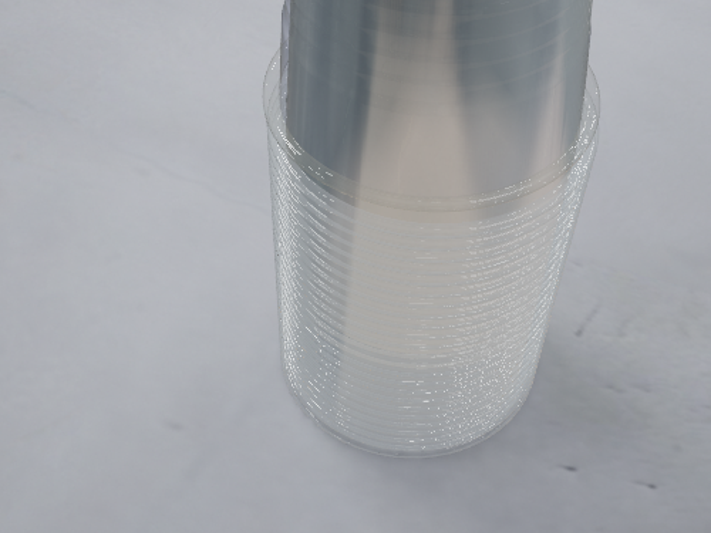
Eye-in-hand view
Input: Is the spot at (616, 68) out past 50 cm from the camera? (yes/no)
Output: No.
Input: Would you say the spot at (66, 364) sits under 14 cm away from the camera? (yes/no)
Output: No.
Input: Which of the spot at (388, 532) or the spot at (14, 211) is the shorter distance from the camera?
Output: spot at (388, 532)
